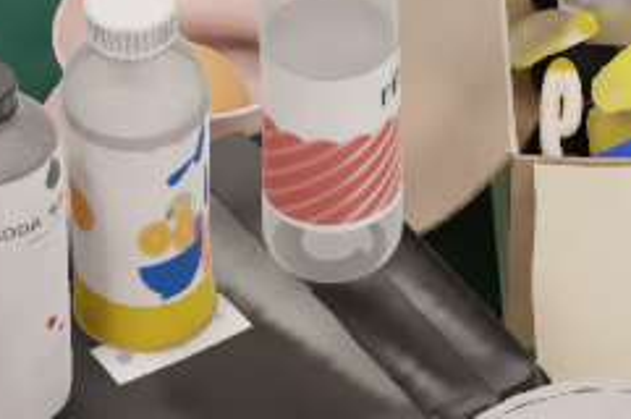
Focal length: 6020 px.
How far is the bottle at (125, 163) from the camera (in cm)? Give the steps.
Physical size: about 6.2 cm
Edge pixels: (68, 166), (208, 161)
Size in the image = sqrt((208 - 68)^2 + (166 - 161)^2) = 140 px
Distance = focal length * physical size / size in the image = 6020 * 6.2 / 140 = 266.6 cm
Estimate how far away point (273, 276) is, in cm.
272.1
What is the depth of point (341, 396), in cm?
266.3
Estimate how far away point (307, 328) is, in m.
2.696
